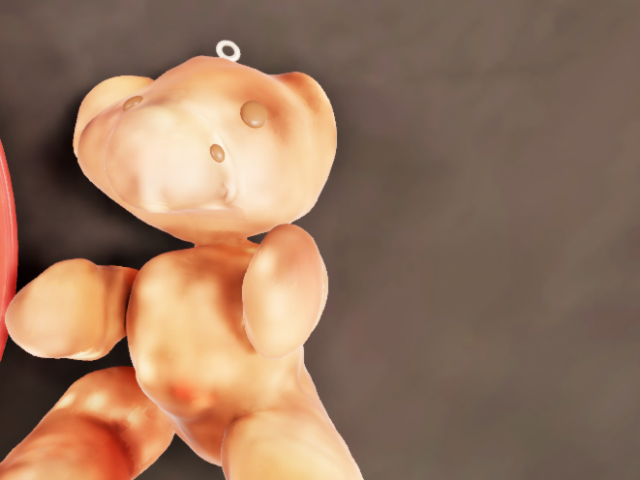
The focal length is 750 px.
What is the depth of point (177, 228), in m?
0.176
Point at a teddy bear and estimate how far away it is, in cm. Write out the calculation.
Location: (206, 114)
Edge pixels: (8, 304), (324, 306)
Apparent span = sqrt((324 - 8)^2 + (306 - 304)^2) = 316 px
Real span ≈ 6.9 cm
Depth = focal length * real span / apparent span = 750 * 6.9 / 316 = 16.4 cm
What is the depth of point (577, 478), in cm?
21.3
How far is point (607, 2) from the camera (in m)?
0.195
